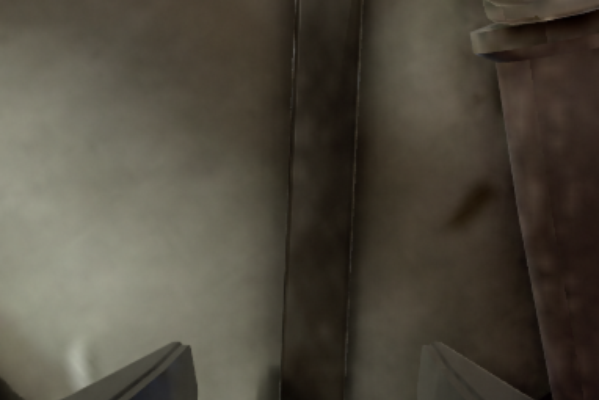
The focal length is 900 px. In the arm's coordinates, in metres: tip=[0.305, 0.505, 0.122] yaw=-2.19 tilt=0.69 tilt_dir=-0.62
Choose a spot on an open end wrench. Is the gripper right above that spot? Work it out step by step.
Open end wrench: at (334, 0)
Where the gripper would land: (311, 330)
Error right in the image ≈ 0.004 m
Error up in the image ≈ 0.056 m
Image right, in the arm's axes = (cos(yaw), sin(yaw)) = (cos(-2.19), sin(-2.19)) = (-0.580, -0.814)
Image up, in the arm's axes = (-sin(yaw), cos(yaw)) = (0.814, -0.580)
Move = error right * image right + error up * image up = 0.004 * (-0.580, -0.814) + 0.056 * (0.814, -0.580) = (0.043, -0.036) m
New position = tip + move = (0.305, 0.505) + (0.043, -0.036) = (0.348, 0.469) m
Length of the move = sqrt(0.043^2 + (-0.036)^2) = 0.056 m
Lined up (within 0.02 m)? 0.056 >= 0.02, so no
